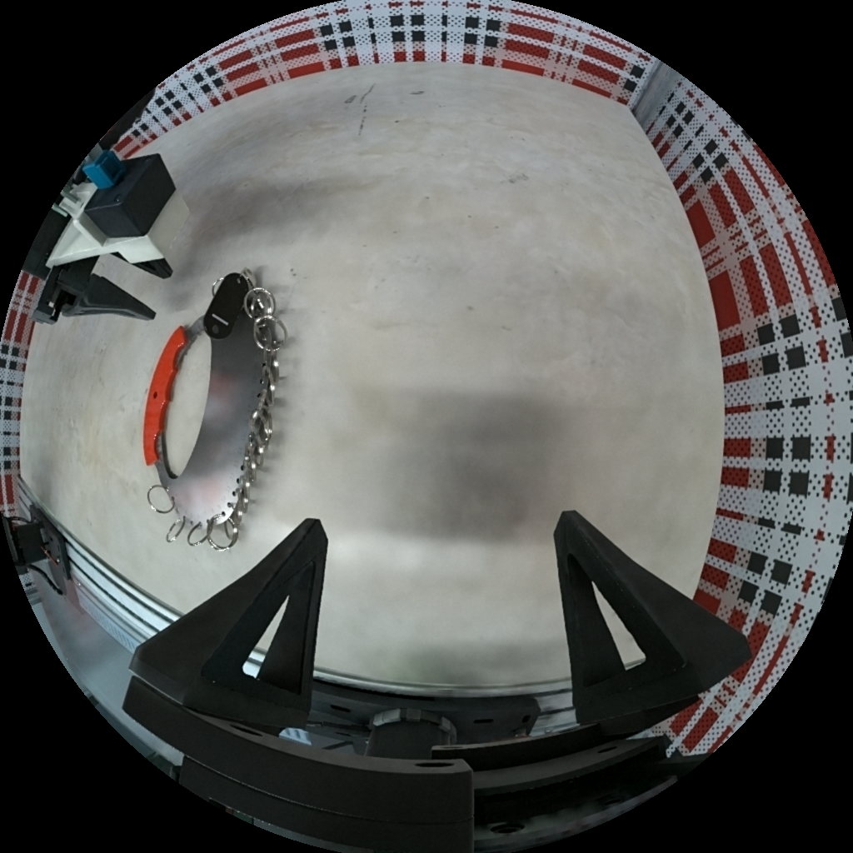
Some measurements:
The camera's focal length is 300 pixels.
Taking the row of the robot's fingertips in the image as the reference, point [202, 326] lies above it.
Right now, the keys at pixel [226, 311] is 18.0 cm from the gripper tips.
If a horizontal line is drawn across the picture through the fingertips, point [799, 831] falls below it.
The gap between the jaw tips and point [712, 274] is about 41.3 cm.
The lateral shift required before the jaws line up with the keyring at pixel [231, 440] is 13.4 cm to the left.
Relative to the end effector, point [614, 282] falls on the right.
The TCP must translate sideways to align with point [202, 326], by 17.5 cm to the left.
